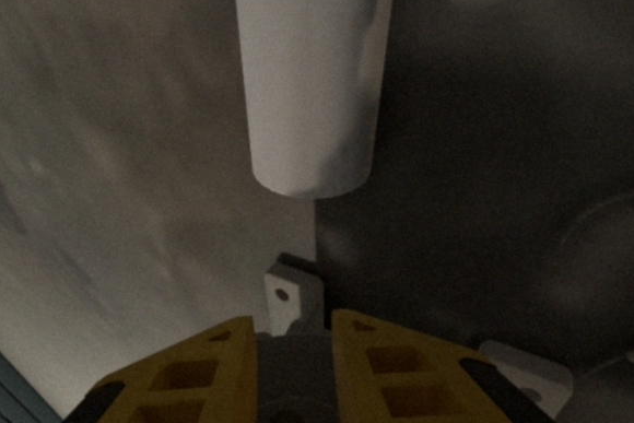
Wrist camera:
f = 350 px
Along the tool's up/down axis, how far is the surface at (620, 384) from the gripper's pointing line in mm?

In the gripper frame, the vertical correction needed to align with the surface at (620, 384) is 55 millimetres down.

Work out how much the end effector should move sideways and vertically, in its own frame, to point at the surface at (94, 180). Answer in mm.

To line the gripper up with the surface at (94, 180) in its own frame, it should move 148 millimetres left and 40 millimetres down.

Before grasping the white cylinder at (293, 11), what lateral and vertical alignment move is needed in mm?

Aiming the tool tip at the white cylinder at (293, 11) without moving forward requires 1 millimetre right and 71 millimetres up.

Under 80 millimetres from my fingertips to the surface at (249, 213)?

No.

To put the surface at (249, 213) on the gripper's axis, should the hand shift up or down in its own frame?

To aim directly at the surface at (249, 213), the end effector must shift, in its own frame, down.

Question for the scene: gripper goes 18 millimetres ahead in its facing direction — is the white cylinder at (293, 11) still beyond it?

Yes.

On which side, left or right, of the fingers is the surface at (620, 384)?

To reach the surface at (620, 384), the hand has to go right.

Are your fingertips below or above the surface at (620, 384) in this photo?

In the photo, the fingertips are above the surface at (620, 384).

